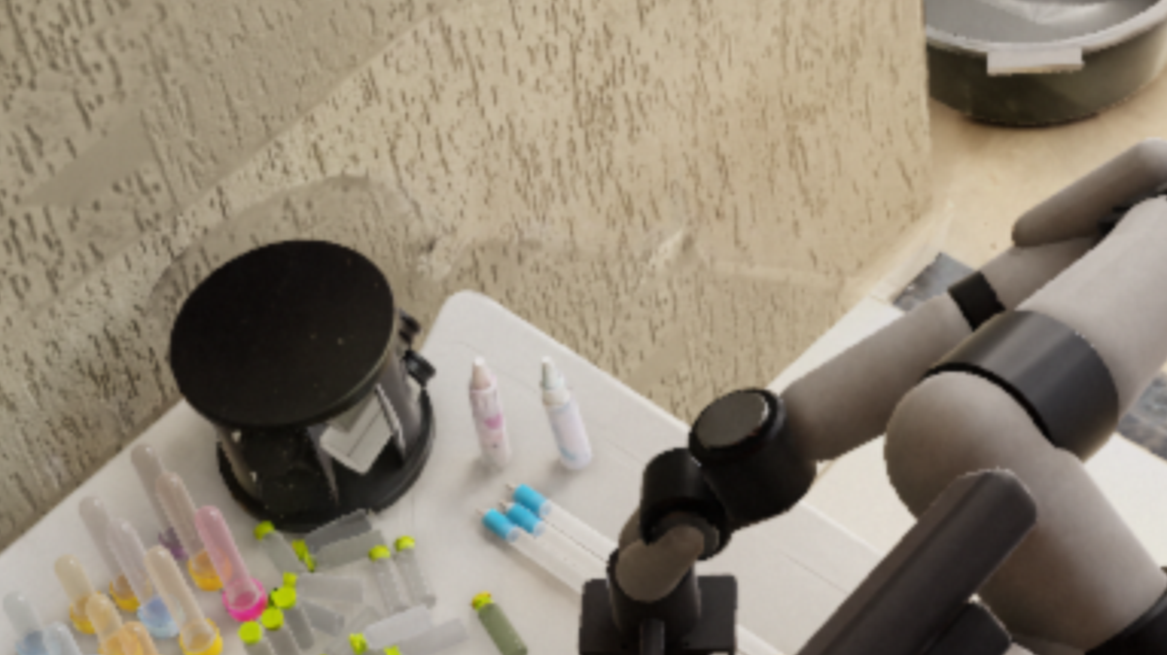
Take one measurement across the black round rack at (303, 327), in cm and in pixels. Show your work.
Physical span ≈ 23.5 cm
Opposite edges: (243, 252), (371, 517)
Apparent span = sqrt((371 - 243)^2 + (517 - 252)^2) = 294 px
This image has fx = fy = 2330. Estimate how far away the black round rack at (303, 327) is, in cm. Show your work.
Distance from the camera = focal length * physical span / apparent span = 2330 * 23.5 / 294 = 186.2 cm
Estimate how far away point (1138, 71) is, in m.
2.901
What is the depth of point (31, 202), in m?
1.807
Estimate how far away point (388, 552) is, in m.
1.839
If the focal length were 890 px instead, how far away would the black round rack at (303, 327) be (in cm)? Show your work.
Distance from the camera = focal length * physical span / apparent span = 890 * 23.5 / 294 = 71.1 cm
